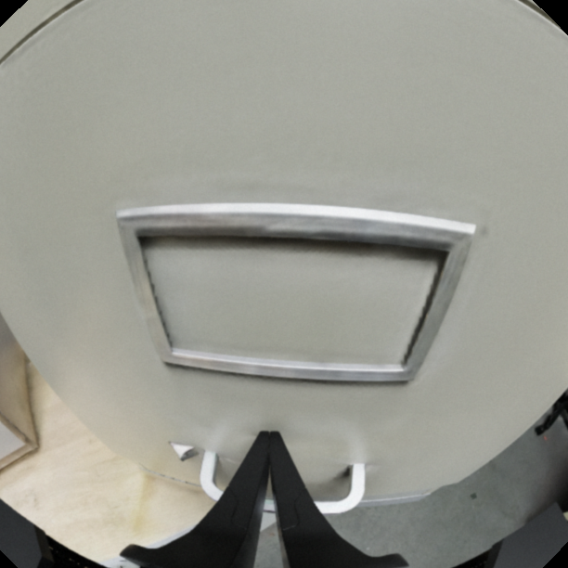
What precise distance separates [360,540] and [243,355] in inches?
49.32

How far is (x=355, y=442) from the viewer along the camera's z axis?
0.352 ft

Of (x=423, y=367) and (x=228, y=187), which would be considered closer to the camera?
(x=228, y=187)

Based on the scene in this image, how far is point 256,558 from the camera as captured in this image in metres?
0.637

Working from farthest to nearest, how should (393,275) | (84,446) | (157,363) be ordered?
1. (84,446)
2. (157,363)
3. (393,275)

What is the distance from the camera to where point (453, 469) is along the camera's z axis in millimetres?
138

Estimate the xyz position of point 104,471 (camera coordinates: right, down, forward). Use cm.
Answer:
(-26.9, 28.0, 25.9)

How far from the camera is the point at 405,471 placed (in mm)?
135

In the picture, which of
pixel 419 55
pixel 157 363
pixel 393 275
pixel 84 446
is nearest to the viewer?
pixel 419 55

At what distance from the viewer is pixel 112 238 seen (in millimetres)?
61

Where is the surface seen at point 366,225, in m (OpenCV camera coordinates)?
(0.017, -0.012, 0.051)

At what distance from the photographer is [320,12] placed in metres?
0.031

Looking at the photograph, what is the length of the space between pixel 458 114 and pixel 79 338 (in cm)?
14.5

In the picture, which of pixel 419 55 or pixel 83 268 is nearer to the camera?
pixel 419 55

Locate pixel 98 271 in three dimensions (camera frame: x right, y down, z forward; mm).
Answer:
(-57, -4, 67)

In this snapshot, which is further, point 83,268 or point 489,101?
point 83,268

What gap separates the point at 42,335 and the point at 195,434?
0.098 m

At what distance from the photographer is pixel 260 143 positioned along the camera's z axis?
0.047 m

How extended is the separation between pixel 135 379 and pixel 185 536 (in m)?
0.069

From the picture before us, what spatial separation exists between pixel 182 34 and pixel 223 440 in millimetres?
157

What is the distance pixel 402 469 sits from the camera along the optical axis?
0.430 feet

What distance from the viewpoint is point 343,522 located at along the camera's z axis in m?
0.776

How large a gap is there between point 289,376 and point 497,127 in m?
0.088
